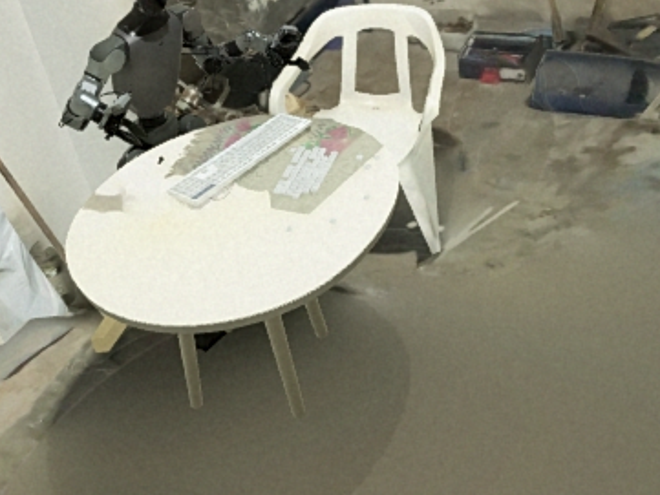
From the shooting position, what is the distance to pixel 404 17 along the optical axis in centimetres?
298.0

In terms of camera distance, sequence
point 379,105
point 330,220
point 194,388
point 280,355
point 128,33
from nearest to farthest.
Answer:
point 330,220 → point 128,33 → point 280,355 → point 194,388 → point 379,105

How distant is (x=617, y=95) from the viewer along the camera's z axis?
11.548 feet

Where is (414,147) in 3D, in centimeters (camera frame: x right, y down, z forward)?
(26.8, -32.2, 279.4)

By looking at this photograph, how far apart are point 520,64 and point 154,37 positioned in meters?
1.976

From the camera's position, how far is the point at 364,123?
3.089 metres

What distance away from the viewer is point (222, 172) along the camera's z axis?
227.7 cm

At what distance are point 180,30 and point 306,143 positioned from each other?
1.583ft

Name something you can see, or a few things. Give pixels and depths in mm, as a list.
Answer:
- white plastic chair (399, 119): 3055 mm
- dark blue block (595, 81): 3570 mm
- white woven sack (19, 287): 2761 mm

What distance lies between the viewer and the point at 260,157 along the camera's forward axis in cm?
230.4

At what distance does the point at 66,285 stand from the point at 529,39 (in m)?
2.267

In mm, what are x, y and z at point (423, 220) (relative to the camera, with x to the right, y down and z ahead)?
(309, -94, 2960)

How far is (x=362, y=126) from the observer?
10.054ft

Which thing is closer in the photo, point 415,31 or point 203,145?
point 203,145

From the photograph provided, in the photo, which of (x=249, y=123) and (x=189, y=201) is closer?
(x=189, y=201)

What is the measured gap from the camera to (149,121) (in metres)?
2.511

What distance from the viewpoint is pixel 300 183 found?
221.5cm

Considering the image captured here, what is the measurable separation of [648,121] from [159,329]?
229.6cm
